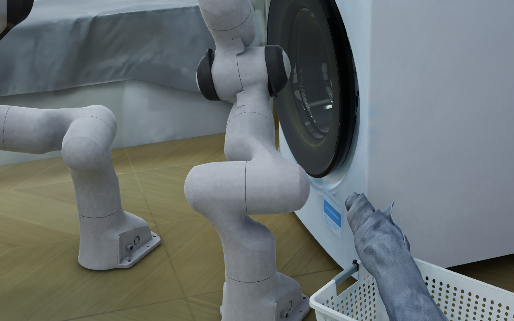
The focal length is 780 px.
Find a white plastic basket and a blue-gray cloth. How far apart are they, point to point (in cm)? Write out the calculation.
White plastic basket: pixel (477, 289), depth ≈ 147.2 cm
Blue-gray cloth: pixel (414, 302), depth ≈ 140.8 cm
Gap in the image plane ≈ 13.4 cm
Depth gap = 147.2 − 140.8 = 6.4 cm
Straight-line distance = √(gap in the image plane² + depth gap²) = √(13.4² + 6.4²) = 14.8 cm
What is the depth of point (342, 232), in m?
1.830
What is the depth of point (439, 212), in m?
1.786
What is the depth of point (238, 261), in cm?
161.2
